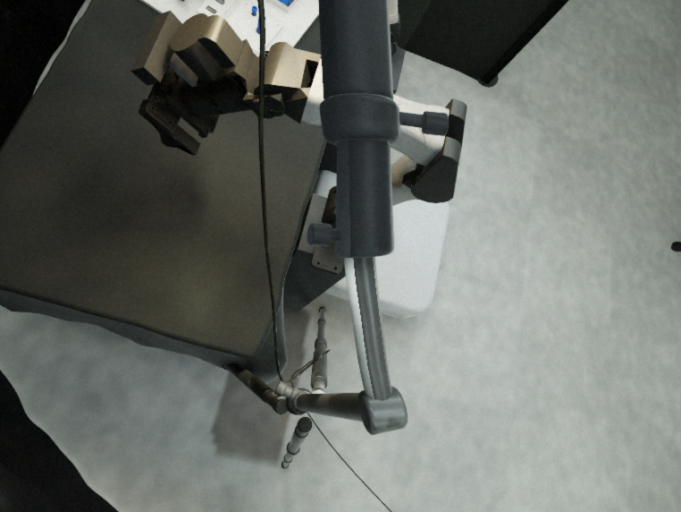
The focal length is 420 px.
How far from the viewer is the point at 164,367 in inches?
57.24

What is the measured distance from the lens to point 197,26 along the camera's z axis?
48.1cm

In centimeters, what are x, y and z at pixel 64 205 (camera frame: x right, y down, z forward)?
(-53.3, -9.8, 80.7)

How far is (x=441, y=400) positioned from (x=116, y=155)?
144.7 cm

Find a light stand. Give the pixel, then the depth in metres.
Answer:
(365, 189), 0.259 metres

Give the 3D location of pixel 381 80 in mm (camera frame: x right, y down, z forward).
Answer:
(24, -105, 248)

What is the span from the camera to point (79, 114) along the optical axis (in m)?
0.859

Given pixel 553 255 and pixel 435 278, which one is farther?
pixel 553 255

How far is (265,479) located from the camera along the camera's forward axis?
1450 millimetres

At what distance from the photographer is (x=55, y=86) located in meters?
0.855

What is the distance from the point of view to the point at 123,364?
1.422 metres

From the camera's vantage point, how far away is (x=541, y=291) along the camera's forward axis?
1.965 m

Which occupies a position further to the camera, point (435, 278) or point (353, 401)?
point (435, 278)

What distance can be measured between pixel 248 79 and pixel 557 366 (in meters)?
1.895

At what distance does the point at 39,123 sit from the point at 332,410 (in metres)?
0.828

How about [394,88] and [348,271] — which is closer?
[348,271]

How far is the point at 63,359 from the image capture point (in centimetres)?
137.9

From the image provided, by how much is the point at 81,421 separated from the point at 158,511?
38.2 centimetres
